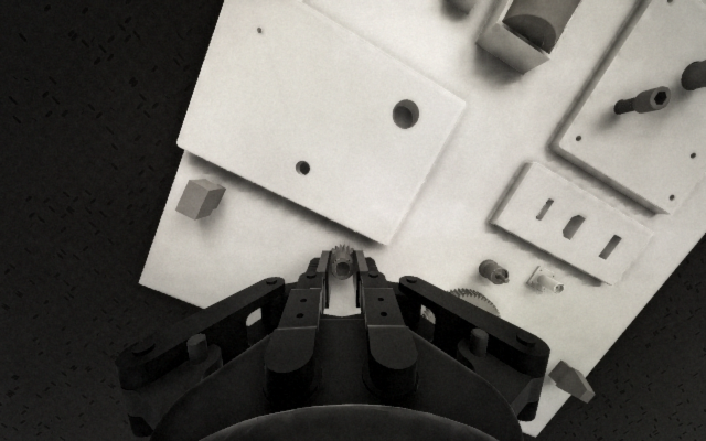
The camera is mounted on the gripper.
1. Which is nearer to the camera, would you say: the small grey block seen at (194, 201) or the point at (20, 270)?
small grey block seen at (194, 201)
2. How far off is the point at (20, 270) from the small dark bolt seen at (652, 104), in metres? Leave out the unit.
0.443
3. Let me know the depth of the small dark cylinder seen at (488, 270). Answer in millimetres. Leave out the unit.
168
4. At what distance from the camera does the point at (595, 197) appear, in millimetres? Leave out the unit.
162
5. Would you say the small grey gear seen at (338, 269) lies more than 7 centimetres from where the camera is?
yes
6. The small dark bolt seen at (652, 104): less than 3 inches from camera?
no
